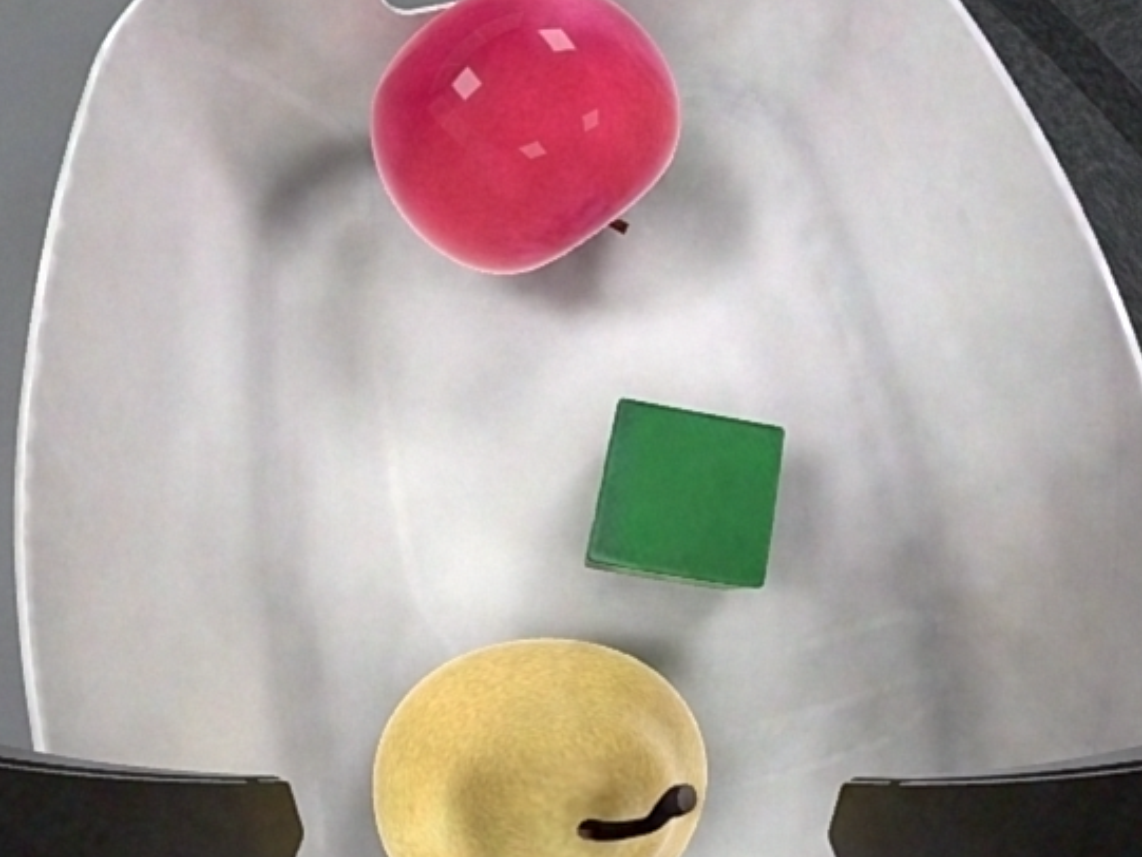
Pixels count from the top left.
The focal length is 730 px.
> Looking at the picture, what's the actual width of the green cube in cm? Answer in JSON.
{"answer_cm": 3.9}
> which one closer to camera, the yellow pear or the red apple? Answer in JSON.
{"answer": "yellow pear"}
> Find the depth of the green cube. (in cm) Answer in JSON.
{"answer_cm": 15.8}
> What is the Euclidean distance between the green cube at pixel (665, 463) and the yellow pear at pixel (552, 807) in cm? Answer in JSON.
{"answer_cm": 8.0}
